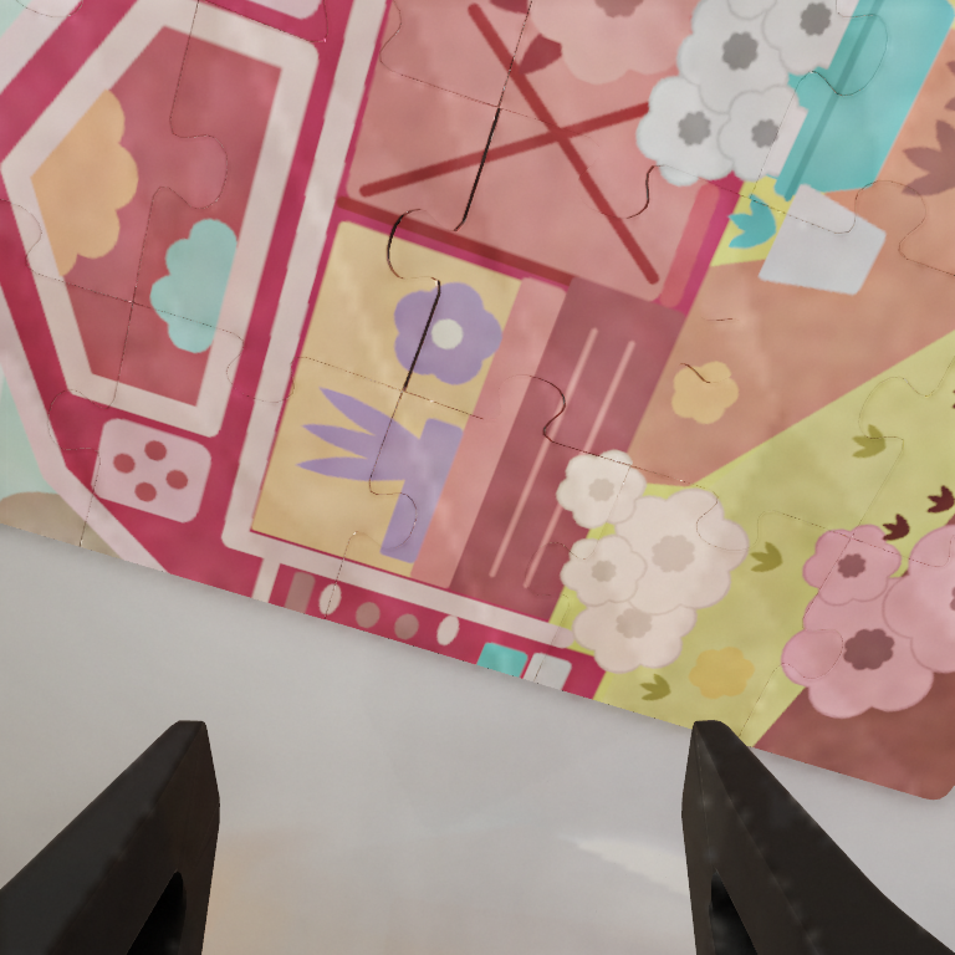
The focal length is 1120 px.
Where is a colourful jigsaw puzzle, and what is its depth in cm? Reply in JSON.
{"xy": [604, 343], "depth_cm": 19.5}
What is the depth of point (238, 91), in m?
0.18
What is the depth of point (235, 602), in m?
0.22
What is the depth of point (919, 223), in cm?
18.5
